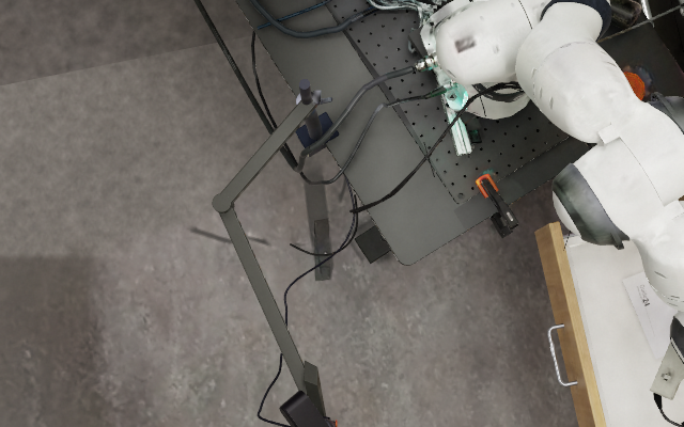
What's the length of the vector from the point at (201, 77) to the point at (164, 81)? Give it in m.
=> Taking depth into account, the point at (201, 77) and the point at (164, 81) are 0.09 m apart.
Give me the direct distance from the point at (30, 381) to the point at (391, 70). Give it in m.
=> A straight line from the point at (30, 381) to the point at (391, 70) would be 1.30 m long.
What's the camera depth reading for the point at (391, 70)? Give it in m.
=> From where the picture was taken, the point at (391, 70) is about 1.99 m away.
